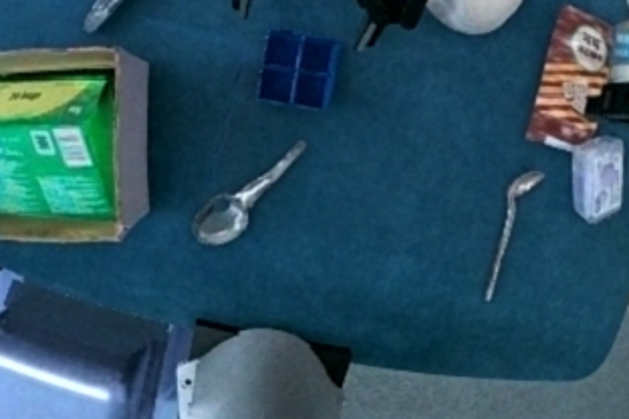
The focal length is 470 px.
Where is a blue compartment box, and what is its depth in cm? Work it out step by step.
Pixel: (287, 57)
Endpoints: (262, 64), (334, 76)
Span in pixels = sqrt((334 - 262)^2 + (76 - 64)^2) = 73 px
Actual span ≈ 6.4 cm
Depth = focal length * actual span / span in pixels = 470 * 6.4 / 73 = 41.2 cm
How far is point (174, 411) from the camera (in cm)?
82.3
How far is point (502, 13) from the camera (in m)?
0.447
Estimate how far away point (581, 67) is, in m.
0.480
